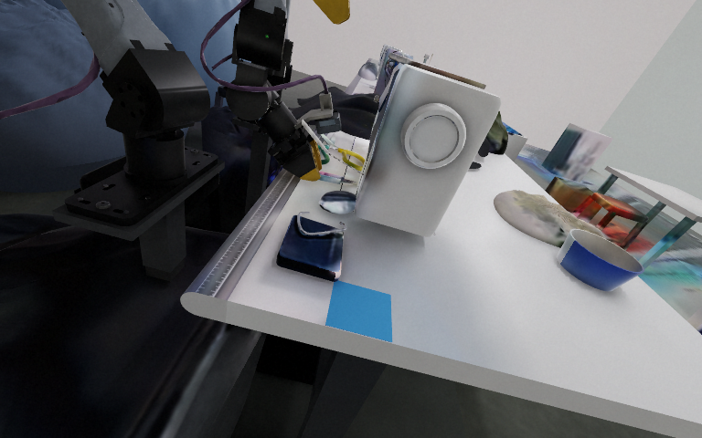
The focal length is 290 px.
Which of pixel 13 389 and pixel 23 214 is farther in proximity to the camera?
pixel 23 214

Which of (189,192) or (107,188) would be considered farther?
(189,192)

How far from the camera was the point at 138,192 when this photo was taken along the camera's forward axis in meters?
0.34

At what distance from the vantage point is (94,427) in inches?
13.15

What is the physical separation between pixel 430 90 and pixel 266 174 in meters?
0.59

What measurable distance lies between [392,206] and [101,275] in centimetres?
43.3

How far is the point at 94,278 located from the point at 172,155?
226 millimetres

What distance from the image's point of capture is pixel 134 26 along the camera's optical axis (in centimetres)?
29.2

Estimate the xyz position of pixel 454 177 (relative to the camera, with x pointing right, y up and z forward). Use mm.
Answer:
(143, 57, 404)

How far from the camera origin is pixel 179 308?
0.47m

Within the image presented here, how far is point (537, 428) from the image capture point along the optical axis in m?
1.07

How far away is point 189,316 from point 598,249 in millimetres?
757

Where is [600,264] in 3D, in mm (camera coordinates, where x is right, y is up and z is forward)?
(416, -75, 486)

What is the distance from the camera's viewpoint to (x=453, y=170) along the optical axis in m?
0.40

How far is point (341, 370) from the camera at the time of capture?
47.3 centimetres

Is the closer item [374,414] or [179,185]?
[179,185]

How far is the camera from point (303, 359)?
104.6 centimetres
